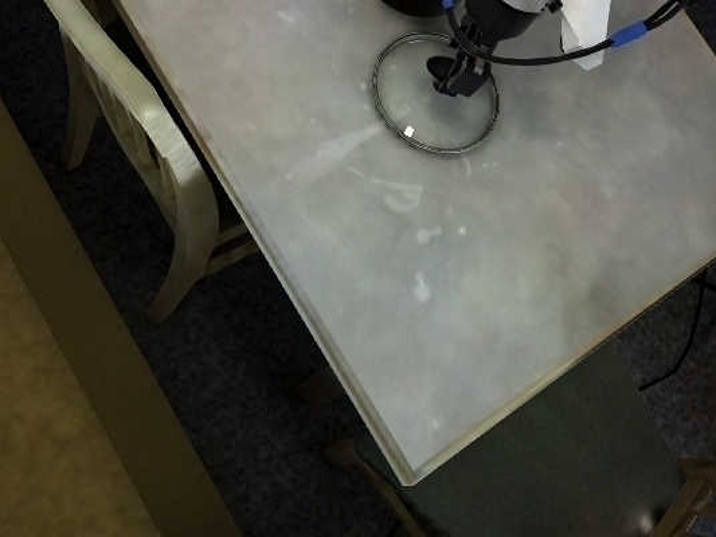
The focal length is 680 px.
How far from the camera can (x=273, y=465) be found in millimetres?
1413

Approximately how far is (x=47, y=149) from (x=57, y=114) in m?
0.086

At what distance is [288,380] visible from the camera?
146.9cm

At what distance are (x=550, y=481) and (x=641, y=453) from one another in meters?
0.182

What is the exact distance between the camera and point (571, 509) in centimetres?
106.5

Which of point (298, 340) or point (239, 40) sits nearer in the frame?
point (239, 40)

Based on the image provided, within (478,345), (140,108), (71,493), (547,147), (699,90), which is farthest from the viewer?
(71,493)

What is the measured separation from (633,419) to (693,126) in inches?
19.43

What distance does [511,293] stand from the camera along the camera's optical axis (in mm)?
811

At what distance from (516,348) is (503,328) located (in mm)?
28

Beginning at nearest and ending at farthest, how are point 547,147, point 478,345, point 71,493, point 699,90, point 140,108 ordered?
point 140,108 < point 478,345 < point 547,147 < point 699,90 < point 71,493

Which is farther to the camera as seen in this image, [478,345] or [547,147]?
[547,147]

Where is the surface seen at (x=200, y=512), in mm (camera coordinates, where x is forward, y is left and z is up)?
(1238, 286, -443)

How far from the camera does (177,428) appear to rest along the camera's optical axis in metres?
1.268

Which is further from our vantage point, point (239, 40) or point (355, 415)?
point (355, 415)

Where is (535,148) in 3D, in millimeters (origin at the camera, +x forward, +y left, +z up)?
(880, -232, 157)

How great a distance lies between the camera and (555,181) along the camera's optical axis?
873 millimetres

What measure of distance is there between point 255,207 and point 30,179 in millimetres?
777

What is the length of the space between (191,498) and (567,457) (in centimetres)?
67.0

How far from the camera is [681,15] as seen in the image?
3.348ft

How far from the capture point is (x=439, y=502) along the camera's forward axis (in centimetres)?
101.5

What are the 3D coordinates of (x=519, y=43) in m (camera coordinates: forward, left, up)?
(0.921, -0.221, 0.308)

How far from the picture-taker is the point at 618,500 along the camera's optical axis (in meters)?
1.091
